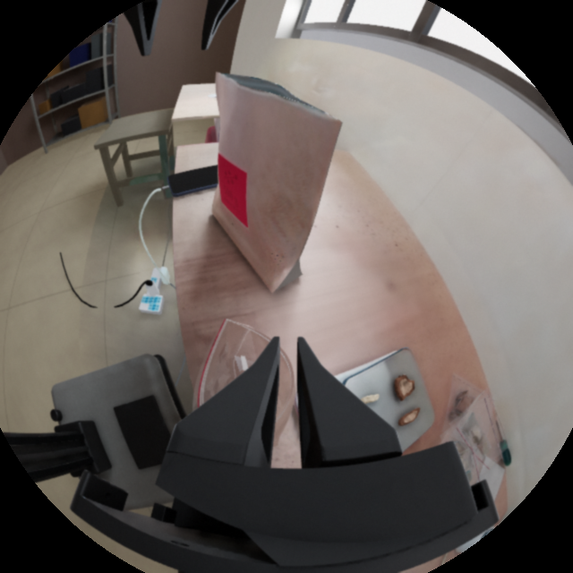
### What's the length of the vector from the brown kraft paper bag at (278, 187) to point (439, 385)? Answer in cm. Tell me briefly.
~37.8 centimeters

### Depth of the phone at (175, 184) from the viewer? Answer in cm. Tell me briefly.
Estimated at 34.7 centimeters.

### Checking: how far is the phone at (175, 184) from the power strip at (157, 303)? Answer in cm. Tell me briefly.
Roughly 59.9 centimeters.

### Out of the power strip at (157, 303) and the brown kraft paper bag at (278, 187), which one is the farther away? Tell me briefly.
the power strip

### Relative to the camera, is point (219, 288) nearer than point (378, 216)? Write 1 for yes and 0 for no.
1

### Straight-line distance, point (259, 322) to point (219, 288)? Answer in cm. Tell me briefly.
I get 6.9 centimeters.

### is point (259, 322) more distant from the lens than point (427, 258)
Write 1 for yes and 0 for no.
0

